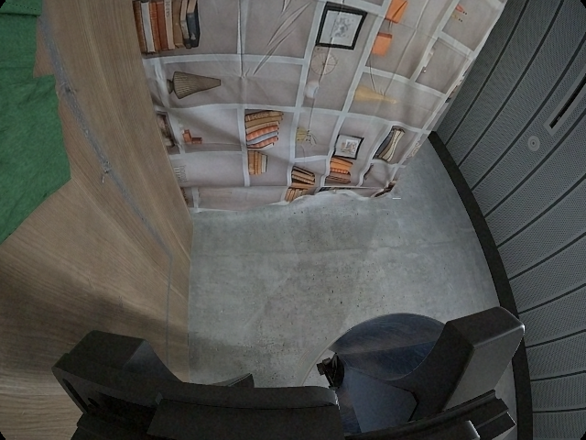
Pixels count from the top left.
Vertically, in the gripper's view, how far is the spot at pixel (52, 257) from the jaws' center line?
Estimate: 3.2 centimetres up.
how much do we shift the wrist sideways to center the fingers on the spot at pixel (52, 257)
Just about 30.1 centimetres to the left.
Based on the hand-eye camera, up or down to aim at the spot at pixel (52, 189)?
Up in the wrist-cam view.
